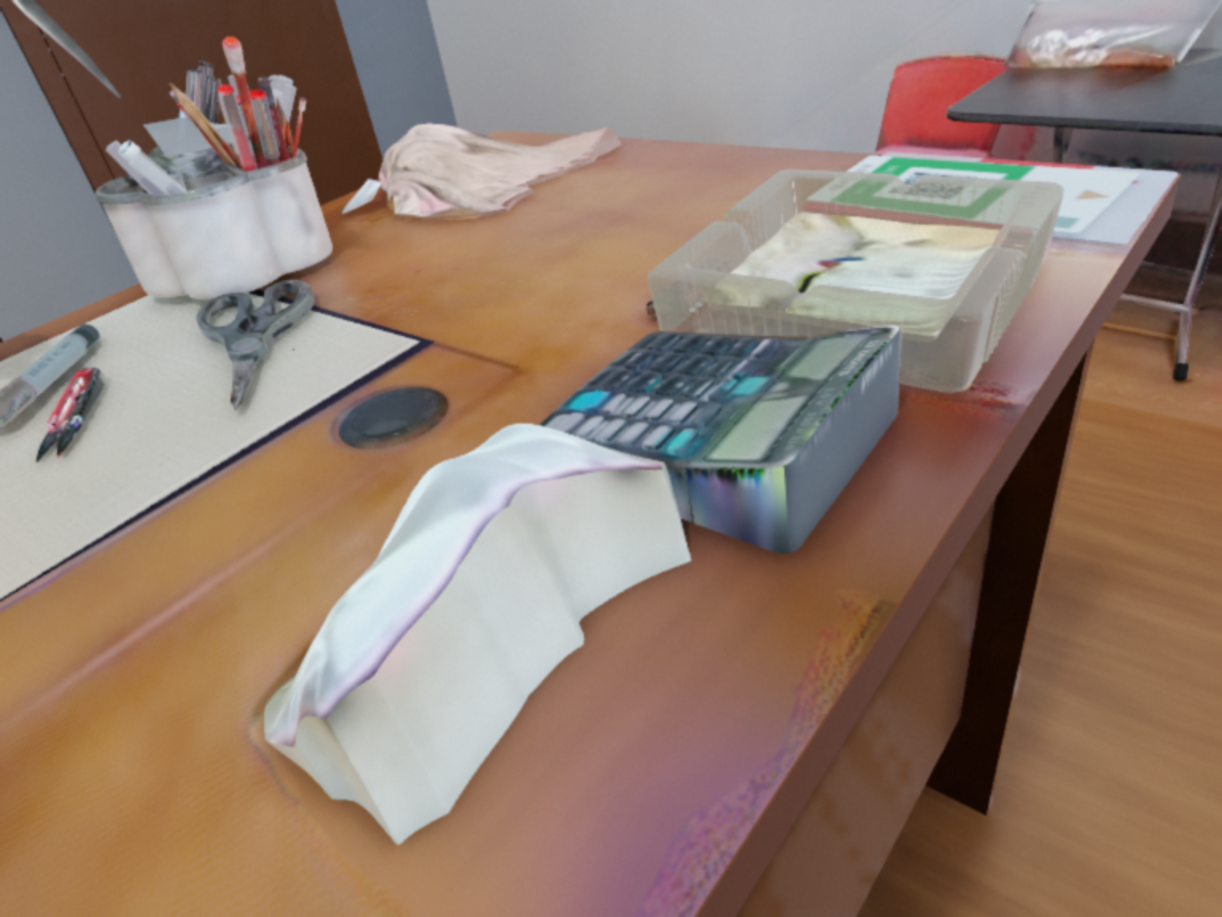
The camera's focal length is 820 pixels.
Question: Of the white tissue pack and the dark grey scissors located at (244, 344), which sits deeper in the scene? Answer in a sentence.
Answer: The dark grey scissors, it's more distant.

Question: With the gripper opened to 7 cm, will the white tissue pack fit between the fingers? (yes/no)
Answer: no

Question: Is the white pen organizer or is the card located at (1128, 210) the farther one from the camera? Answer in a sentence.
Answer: The white pen organizer lies farther out.

